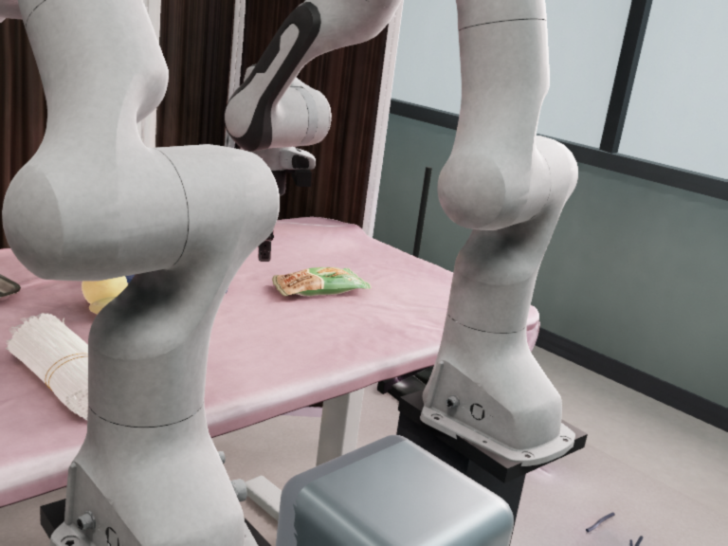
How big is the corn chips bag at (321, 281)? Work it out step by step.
Actual size ≈ 18.7 cm
Edge pixels: (272, 281), (364, 281)
Apparent size = 364 − 272 = 92 px
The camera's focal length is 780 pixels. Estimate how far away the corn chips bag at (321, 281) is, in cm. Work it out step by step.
Distance from the camera = focal length × actual size / apparent size = 780 × 18.7 / 92 = 158.5 cm
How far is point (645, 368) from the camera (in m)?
2.944
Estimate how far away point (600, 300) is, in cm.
303.4
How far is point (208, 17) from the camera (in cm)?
183.6
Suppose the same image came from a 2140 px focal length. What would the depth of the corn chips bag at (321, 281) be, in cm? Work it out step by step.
Distance from the camera = focal length × actual size / apparent size = 2140 × 18.7 / 92 = 435.0 cm
